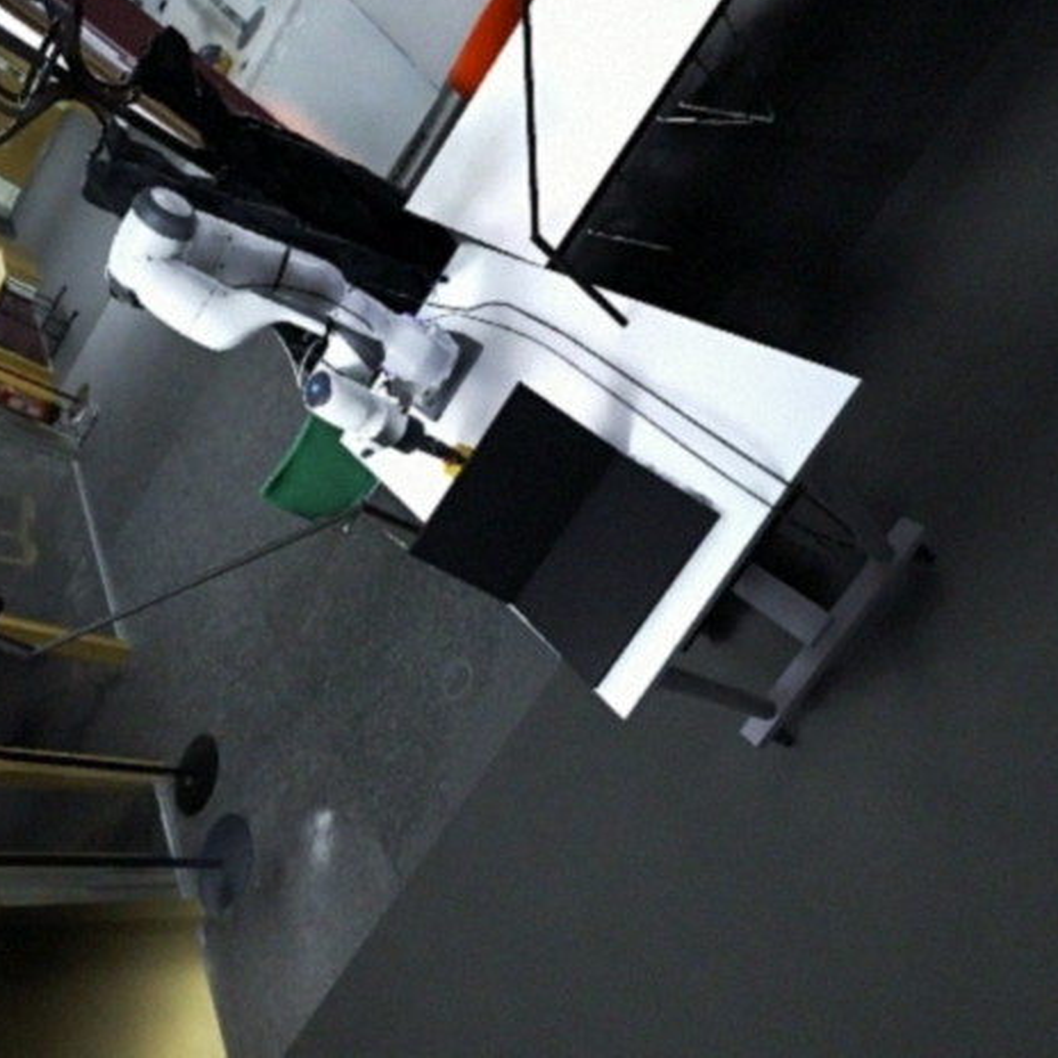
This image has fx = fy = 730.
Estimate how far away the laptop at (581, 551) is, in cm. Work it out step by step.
Real size ≈ 38.1 cm
Edge pixels: (460, 470), (658, 602)
Size in the image = √((658 - 460)² + (602 - 470)²) = 238 px
Distance from the camera = focal length · real size / size in the image = 730 · 38.1 / 238 = 116.9 cm
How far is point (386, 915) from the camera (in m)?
2.271
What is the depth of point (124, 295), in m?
1.290
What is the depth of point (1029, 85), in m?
1.811
